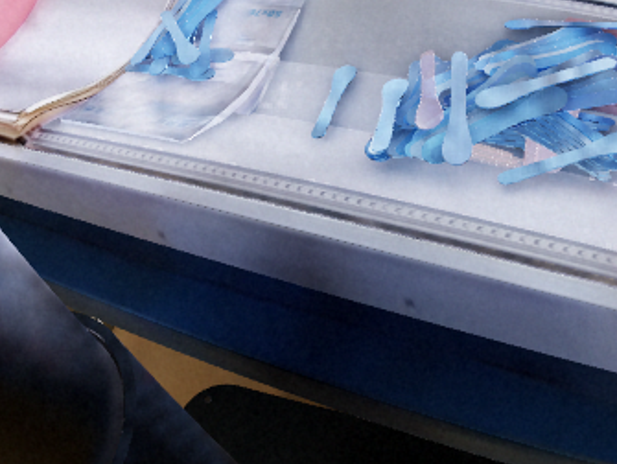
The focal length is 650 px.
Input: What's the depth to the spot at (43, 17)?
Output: 835 millimetres
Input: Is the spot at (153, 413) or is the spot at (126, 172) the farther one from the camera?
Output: The spot at (126, 172)
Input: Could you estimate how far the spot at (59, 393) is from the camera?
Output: 283 millimetres
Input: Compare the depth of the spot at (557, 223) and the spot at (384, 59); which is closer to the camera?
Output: The spot at (557, 223)
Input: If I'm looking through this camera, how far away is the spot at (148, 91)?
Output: 660 millimetres
